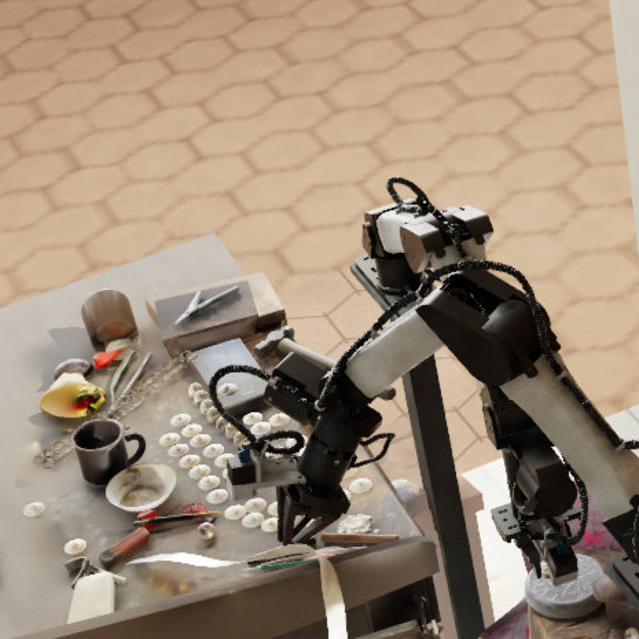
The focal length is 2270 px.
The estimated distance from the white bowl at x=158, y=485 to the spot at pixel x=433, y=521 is 63 cm.
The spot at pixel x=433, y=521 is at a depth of 344 cm.
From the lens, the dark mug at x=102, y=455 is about 295 cm away.
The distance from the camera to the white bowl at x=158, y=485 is 295 cm.
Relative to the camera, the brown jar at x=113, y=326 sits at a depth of 320 cm.
